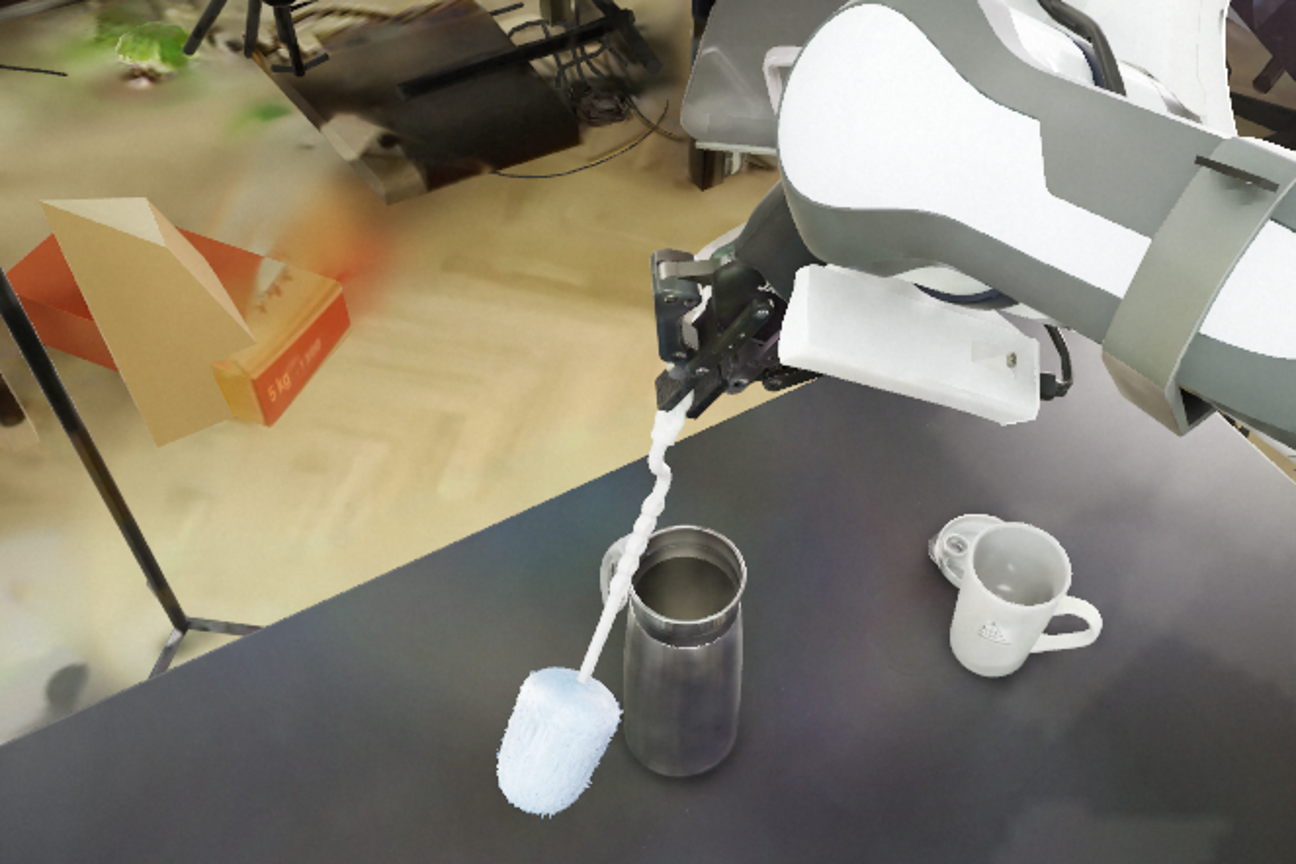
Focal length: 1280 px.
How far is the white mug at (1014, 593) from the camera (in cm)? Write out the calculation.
Real size ≈ 10.8 cm
Edges: (954, 616), (1070, 573)
Size in pixels = √((1070 − 954)² + (616 − 573)²) = 124 px
Depth = focal length × real size / size in pixels = 1280 × 10.8 / 124 = 111.5 cm
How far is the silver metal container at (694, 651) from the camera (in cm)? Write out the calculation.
Real size ≈ 8.8 cm
Edges: (624, 648), (742, 654)
Size in pixels = √((742 − 624)² + (654 − 648)²) = 118 px
Depth = focal length × real size / size in pixels = 1280 × 8.8 / 118 = 95.5 cm
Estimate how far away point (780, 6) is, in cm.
226.9
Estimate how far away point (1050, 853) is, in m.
1.02
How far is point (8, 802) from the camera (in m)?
1.00
